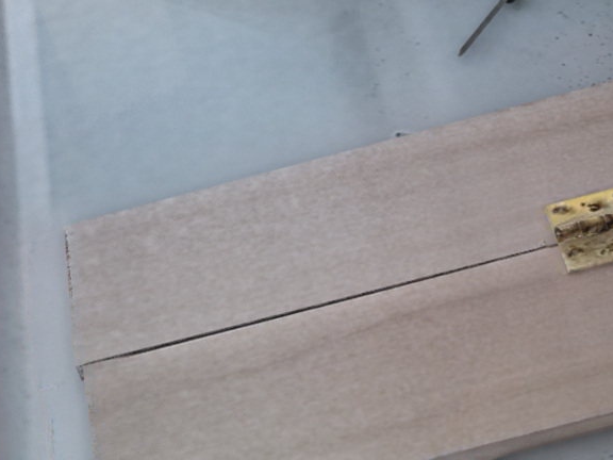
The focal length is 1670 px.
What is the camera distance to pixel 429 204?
1.339 meters

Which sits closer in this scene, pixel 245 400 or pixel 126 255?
pixel 245 400

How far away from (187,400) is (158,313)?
96 mm

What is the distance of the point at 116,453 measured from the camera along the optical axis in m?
1.225

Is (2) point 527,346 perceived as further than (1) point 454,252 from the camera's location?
No

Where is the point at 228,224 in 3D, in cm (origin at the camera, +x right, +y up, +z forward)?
(-6.4, 0.5, 136.9)

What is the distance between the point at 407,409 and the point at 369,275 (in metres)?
0.138

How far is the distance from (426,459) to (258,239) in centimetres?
26.9

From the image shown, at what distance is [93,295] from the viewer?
4.404 ft

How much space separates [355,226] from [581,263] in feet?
0.618

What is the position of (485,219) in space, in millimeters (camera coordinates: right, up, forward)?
(142, 8, 1315)

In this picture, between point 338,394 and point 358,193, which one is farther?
point 358,193

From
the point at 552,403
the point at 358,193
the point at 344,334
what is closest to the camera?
the point at 552,403

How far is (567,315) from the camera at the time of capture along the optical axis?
4.038 ft

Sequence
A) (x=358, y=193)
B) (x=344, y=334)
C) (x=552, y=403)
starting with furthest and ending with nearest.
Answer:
1. (x=358, y=193)
2. (x=344, y=334)
3. (x=552, y=403)

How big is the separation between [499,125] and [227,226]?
242mm

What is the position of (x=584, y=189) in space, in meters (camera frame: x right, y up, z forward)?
(0.221, 0.032, 1.317)

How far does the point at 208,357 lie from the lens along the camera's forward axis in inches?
50.08

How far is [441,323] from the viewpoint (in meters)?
1.250

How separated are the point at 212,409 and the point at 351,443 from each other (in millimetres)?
114

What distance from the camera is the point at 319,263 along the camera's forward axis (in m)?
1.317

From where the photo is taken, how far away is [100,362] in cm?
129.0

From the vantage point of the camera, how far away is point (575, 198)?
1.308m
